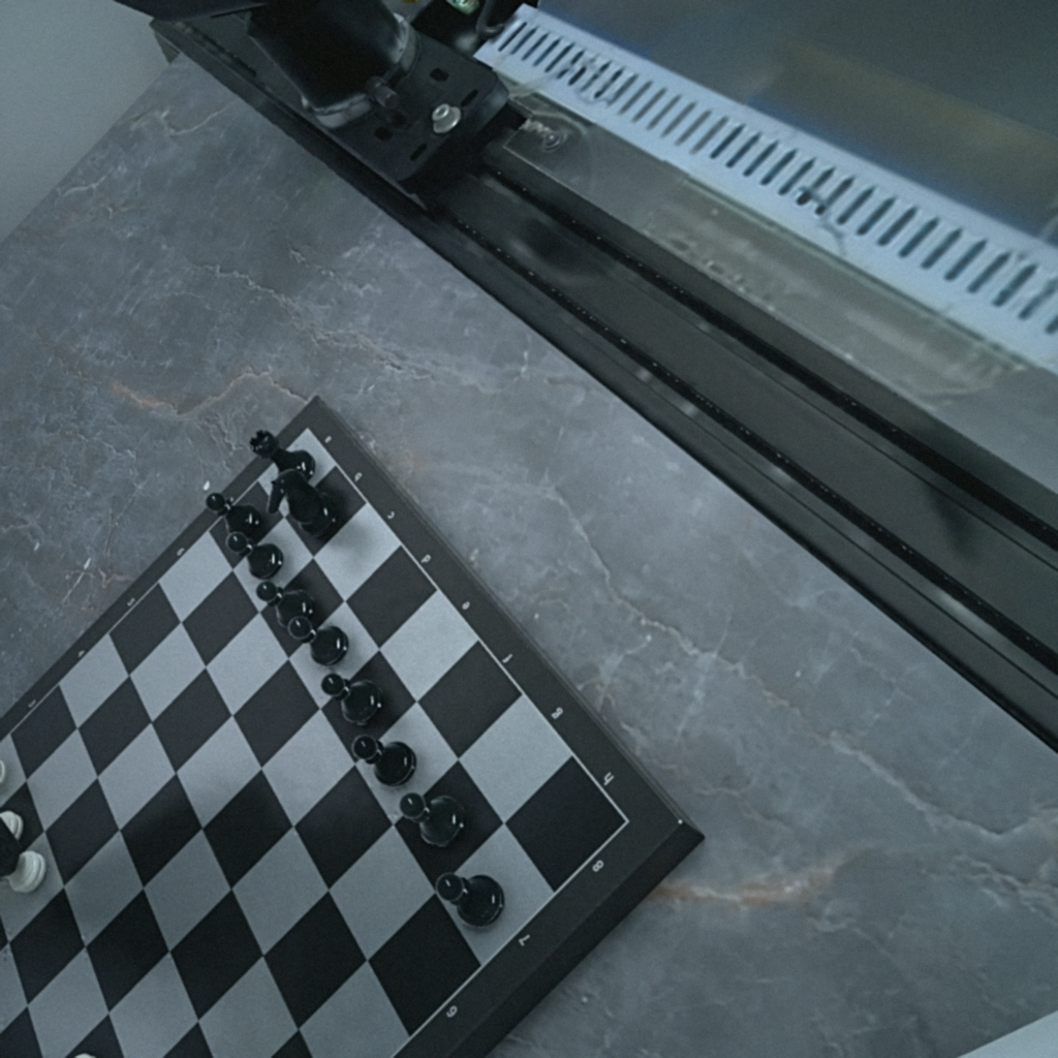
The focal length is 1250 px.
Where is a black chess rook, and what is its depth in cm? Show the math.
Position in the image: (283, 463)
Edge pixels: (249, 440), (312, 474)
Apparent span = √((312 − 249)² + (474 − 440)²) = 72 px
Real span ≈ 3.1 cm
Depth = focal length × real span / apparent span = 1250 × 3.1 / 72 = 53.8 cm
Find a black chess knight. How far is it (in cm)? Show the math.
Position in the image: (301, 500)
Edge pixels: (271, 486), (336, 519)
Apparent span = √((336 − 271)² + (519 − 486)²) = 73 px
Real span ≈ 3.1 cm
Depth = focal length × real span / apparent span = 1250 × 3.1 / 73 = 53.1 cm
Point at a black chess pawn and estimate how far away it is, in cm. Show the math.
Position in the image: (240, 519)
Edge pixels: (207, 507), (258, 526)
Apparent span = √((258 − 207)² + (526 − 507)²) = 54 px
Real span ≈ 2.3 cm
Depth = focal length × real span / apparent span = 1250 × 2.3 / 54 = 53.2 cm
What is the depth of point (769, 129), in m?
0.514
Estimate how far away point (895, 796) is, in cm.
36.3
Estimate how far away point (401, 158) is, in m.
0.598
